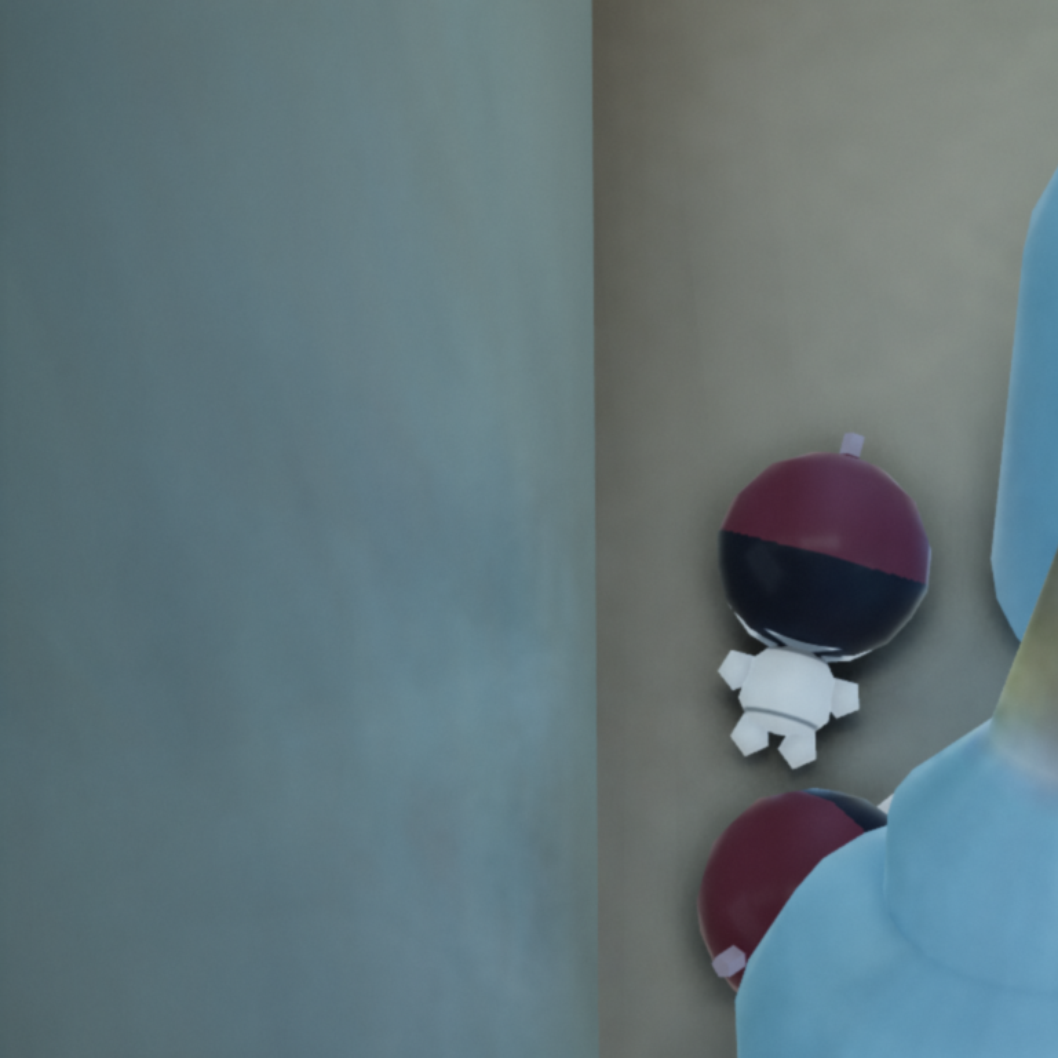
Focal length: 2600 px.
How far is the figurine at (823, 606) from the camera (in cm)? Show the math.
True span ≈ 2.6 cm
Opposite edges: (822, 452), (825, 723)
Apparent span = sqrt((825 - 822)^2 + (723 - 452)^2) = 271 px
Depth = focal length * true span / apparent span = 2600 * 2.6 / 271 = 24.9 cm
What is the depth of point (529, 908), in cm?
20.3
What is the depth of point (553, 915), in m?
0.216
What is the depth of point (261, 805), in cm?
11.9
